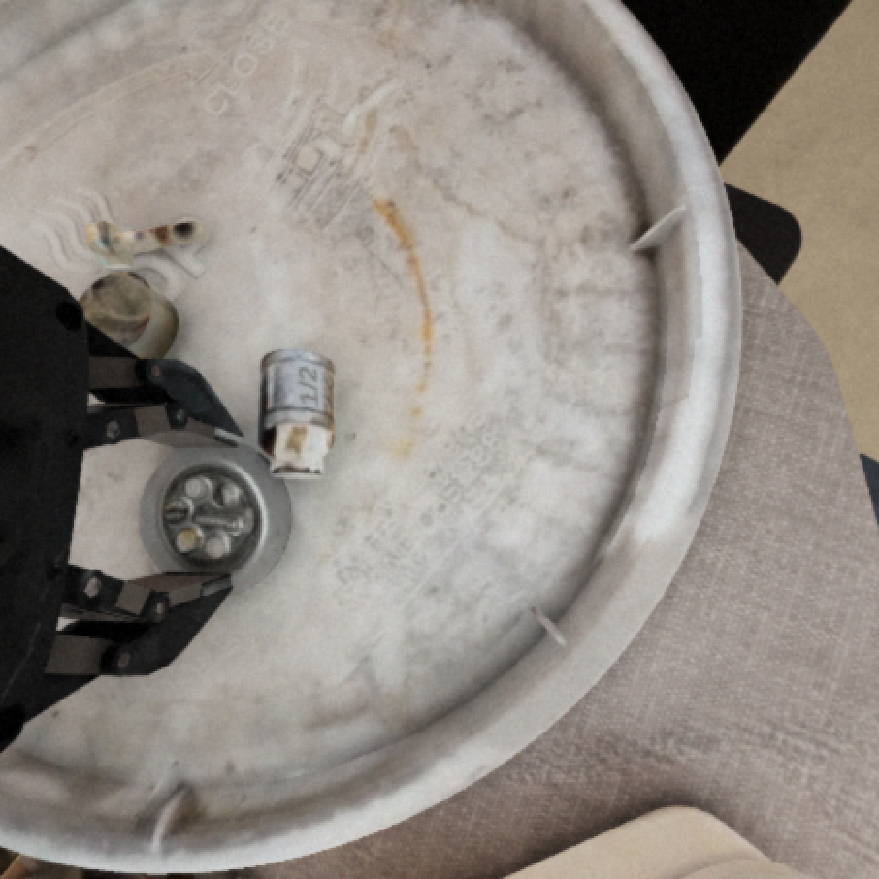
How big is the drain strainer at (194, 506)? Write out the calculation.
True size ≈ 6.5 cm
Endpoints: (143, 489), (288, 538)
Size in the image = sqrt((288 - 143)^2 + (538 - 489)^2) = 153 px
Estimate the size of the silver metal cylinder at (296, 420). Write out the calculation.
True size ≈ 4.9 cm
Endpoints: (296, 349), (296, 479)
Size in the image = 479 - 349 = 130 px
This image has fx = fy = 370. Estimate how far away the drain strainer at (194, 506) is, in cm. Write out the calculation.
Distance = focal length * true size / size in the image = 370 * 6.5 / 153 = 15.7 cm
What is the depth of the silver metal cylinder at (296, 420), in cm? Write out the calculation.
Distance = focal length * true size / size in the image = 370 * 4.9 / 130 = 13.9 cm
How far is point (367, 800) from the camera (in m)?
0.13
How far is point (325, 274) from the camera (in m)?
0.17
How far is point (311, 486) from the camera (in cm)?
16.2
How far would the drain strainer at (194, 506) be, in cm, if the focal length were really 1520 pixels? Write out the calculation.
Distance = focal length * true size / size in the image = 1520 * 6.5 / 153 = 64.6 cm
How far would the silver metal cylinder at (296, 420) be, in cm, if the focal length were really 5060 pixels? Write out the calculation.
Distance = focal length * true size / size in the image = 5060 * 4.9 / 130 = 190.7 cm
